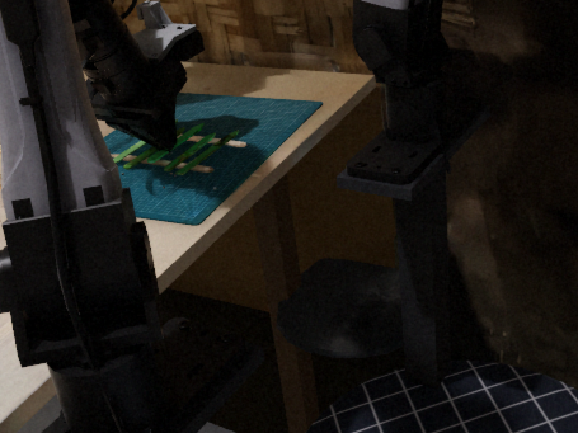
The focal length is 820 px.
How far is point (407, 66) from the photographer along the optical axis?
777 mm

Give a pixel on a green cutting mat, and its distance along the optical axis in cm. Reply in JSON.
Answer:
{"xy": [183, 197], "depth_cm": 80.3}

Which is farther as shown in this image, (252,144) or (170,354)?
(252,144)

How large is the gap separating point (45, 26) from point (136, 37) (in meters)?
0.40

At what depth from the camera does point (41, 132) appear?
1.454ft

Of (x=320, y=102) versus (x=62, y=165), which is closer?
(x=62, y=165)

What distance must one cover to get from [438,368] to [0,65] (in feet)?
2.23

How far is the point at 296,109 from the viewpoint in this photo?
96.5 cm

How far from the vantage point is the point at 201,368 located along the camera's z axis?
1.815 feet

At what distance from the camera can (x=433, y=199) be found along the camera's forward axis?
0.86 m

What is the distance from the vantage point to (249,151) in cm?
87.8

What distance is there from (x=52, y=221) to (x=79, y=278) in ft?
0.12

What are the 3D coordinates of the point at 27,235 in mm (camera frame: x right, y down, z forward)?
(-145, 11, 455)

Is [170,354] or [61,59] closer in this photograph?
[61,59]

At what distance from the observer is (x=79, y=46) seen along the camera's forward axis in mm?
740

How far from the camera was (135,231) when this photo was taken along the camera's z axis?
1.579 ft

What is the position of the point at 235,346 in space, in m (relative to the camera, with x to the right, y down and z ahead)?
(-0.037, 0.090, 0.570)

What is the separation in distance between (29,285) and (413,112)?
46.0 cm
